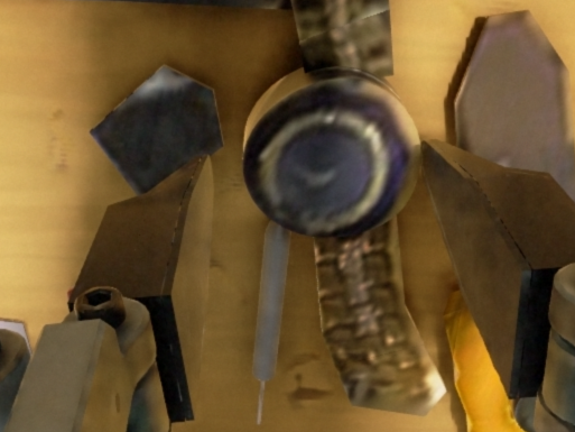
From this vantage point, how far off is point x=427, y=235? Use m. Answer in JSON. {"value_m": 0.162}
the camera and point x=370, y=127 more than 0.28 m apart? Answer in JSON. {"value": false}
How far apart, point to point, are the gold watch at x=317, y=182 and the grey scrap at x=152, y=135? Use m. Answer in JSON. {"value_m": 0.036}
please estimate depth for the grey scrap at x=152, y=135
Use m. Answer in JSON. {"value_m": 0.146}
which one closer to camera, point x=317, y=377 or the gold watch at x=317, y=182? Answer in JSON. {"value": "gold watch at x=317, y=182"}
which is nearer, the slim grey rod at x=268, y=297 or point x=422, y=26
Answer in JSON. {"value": "point x=422, y=26"}
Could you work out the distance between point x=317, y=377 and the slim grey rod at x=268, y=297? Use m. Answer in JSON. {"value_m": 0.032}
